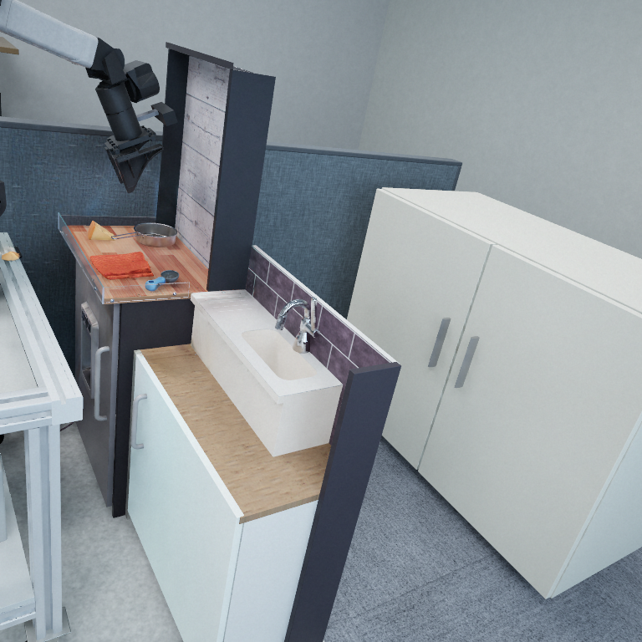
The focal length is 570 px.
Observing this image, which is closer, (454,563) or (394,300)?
(454,563)

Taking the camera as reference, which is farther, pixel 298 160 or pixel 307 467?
pixel 298 160

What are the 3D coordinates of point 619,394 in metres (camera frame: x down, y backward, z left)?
(0.141, -1.093, -0.570)

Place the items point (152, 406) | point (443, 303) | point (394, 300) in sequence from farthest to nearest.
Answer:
1. point (394, 300)
2. point (443, 303)
3. point (152, 406)

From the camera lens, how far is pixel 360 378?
2.557 ft

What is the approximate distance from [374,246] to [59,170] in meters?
0.846

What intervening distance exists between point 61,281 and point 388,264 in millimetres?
872

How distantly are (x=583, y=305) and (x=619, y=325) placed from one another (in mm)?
81

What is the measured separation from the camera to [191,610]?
100.0 cm

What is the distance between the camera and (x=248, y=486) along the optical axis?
0.857m

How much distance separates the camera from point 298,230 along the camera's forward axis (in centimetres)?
178.3

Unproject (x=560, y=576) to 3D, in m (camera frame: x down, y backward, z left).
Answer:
(0.560, -1.256, -0.525)

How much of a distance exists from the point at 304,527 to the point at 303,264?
42.70 inches

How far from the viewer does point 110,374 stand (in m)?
1.151

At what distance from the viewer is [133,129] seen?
116.8 cm

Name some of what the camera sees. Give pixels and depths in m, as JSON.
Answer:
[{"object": "white cupboard", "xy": [206, 533], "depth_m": 0.900}, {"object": "orange cloth", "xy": [140, 267], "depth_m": 1.186}, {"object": "silver metal container", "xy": [148, 238], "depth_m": 1.313}]

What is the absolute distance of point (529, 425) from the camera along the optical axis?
127.2 cm

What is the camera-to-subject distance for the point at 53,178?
4.422 feet
